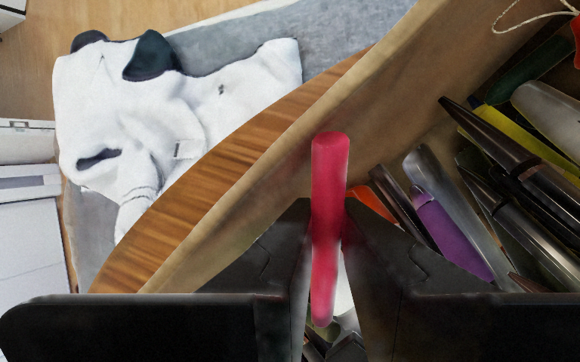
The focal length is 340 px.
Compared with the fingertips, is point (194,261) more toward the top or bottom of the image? bottom
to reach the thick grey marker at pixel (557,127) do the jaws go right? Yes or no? yes
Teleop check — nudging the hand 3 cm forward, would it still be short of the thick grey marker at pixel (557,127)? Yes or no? no
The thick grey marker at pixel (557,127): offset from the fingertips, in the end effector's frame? 7.6 cm to the right / 2.4 cm up / 1.6 cm forward
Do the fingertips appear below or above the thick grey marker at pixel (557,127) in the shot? below
